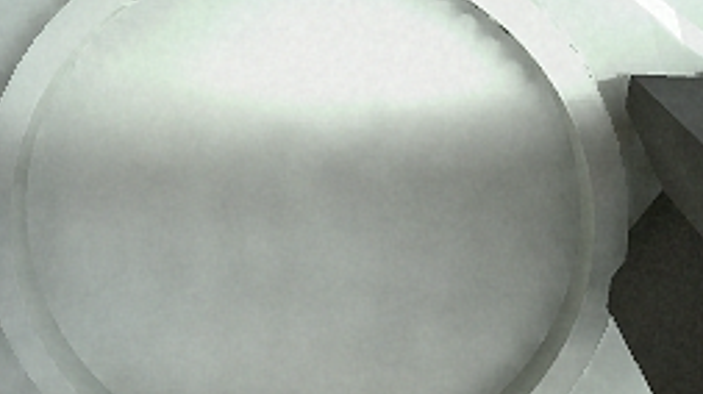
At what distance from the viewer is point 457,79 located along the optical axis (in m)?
0.10

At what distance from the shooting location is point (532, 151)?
0.10 meters

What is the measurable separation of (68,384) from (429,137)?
4.2 cm

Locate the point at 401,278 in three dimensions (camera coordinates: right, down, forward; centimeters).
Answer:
(0.5, 0.8, 10.3)

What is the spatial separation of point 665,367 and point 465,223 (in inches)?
0.98

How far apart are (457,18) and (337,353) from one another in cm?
3.5

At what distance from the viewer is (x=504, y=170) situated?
10.0 centimetres

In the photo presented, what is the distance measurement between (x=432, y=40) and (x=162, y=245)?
0.104 ft

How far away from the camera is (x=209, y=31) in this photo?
9.5cm

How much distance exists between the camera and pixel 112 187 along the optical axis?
10.0cm

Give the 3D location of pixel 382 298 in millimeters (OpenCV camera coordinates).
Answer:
(3, 10, 104)

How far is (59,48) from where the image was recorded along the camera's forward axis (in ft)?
0.30

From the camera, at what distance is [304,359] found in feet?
0.35

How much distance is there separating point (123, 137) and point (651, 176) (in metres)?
0.05

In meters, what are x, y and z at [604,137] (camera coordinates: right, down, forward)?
(0.022, -0.005, 0.095)

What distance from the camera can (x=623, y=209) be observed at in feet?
0.32

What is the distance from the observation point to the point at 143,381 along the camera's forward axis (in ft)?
0.35
